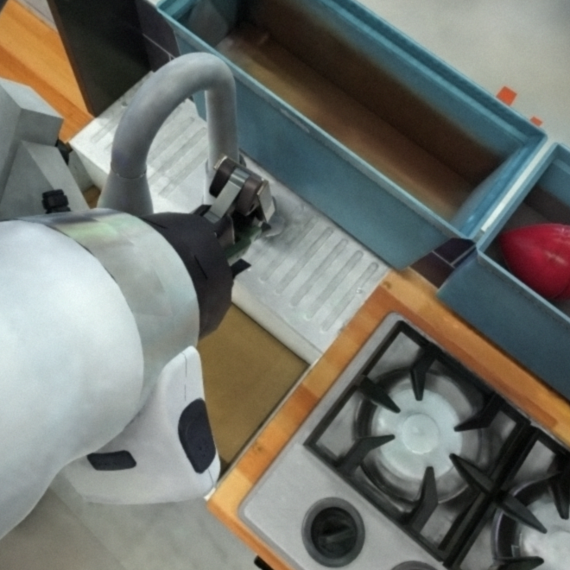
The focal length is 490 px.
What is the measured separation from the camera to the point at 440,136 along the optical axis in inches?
14.69

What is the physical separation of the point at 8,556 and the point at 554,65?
166.0cm

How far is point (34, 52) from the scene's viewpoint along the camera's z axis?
1.656 ft

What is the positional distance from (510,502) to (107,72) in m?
0.51

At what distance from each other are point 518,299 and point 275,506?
0.24m

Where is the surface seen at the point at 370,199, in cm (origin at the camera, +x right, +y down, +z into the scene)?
(6.1, -6.1, 35.3)

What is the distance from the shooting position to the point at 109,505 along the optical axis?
89.5 centimetres

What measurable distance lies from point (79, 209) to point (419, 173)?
260 millimetres

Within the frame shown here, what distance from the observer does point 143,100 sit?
0.25 meters

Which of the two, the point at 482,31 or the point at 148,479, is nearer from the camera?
the point at 148,479

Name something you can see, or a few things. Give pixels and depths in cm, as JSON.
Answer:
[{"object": "grey tap faucet", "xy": [126, 144], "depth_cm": 26.1}, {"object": "stove knob", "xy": [342, 537], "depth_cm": 36.2}, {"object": "blue planter box", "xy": [422, 129], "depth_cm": 37.9}, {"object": "toy stove", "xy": [492, 550], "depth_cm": 38.8}]

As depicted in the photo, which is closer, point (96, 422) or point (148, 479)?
point (96, 422)

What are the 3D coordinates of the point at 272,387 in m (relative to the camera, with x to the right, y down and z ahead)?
(-0.013, 0.108, 0.515)

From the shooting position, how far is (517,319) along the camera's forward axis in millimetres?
350

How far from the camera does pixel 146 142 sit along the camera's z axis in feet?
0.86

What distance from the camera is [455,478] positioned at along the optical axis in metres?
0.40

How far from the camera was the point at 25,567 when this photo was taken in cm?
85.3

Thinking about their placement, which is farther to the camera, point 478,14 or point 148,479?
point 478,14
